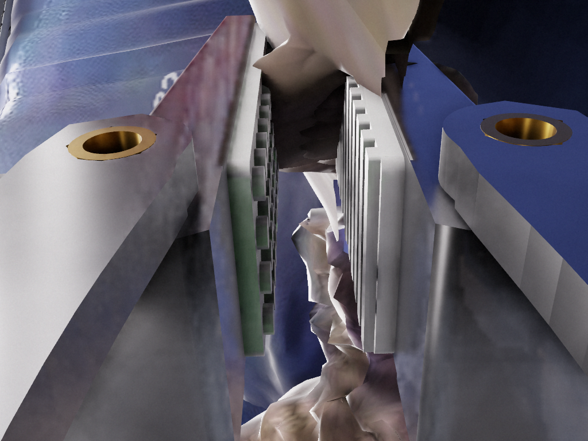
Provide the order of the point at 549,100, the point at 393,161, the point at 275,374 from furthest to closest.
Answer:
the point at 275,374, the point at 549,100, the point at 393,161

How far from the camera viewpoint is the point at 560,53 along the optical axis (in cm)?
11.8

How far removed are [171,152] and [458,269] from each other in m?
0.021

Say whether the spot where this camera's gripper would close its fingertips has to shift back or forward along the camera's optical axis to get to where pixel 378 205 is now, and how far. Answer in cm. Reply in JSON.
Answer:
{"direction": "back", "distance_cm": 4.7}

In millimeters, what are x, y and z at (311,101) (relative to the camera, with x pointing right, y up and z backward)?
(2, 15, -78)

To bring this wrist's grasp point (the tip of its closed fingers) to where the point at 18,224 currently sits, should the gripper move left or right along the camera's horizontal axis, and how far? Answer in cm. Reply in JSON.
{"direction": "left", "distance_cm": 1.7}

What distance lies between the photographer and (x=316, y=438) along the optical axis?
46.7 centimetres

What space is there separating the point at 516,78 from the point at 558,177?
0.110 metres

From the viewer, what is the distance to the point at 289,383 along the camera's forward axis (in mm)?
674

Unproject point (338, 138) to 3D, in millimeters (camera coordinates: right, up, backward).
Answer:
(6, 12, -92)

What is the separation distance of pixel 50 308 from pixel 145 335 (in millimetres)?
18

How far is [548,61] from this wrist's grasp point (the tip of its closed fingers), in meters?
0.053

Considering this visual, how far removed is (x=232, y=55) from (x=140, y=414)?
4.7 cm

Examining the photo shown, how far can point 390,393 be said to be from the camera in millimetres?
455

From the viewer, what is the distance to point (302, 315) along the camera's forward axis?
0.631m

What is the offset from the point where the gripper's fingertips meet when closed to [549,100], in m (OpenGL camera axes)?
(0.049, 0.003, -0.023)

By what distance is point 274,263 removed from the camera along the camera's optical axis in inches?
2.80

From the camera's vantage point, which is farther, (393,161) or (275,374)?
(275,374)

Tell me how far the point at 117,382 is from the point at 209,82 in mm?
35

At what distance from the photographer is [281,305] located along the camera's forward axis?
2.126 ft

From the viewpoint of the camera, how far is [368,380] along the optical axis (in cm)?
46.4

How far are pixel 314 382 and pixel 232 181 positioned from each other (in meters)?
0.534

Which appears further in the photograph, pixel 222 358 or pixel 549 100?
pixel 549 100

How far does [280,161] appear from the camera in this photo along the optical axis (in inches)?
3.72

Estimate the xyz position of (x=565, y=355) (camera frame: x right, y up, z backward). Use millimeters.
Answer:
(20, -10, -46)

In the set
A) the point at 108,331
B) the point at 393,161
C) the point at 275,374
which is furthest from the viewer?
the point at 275,374
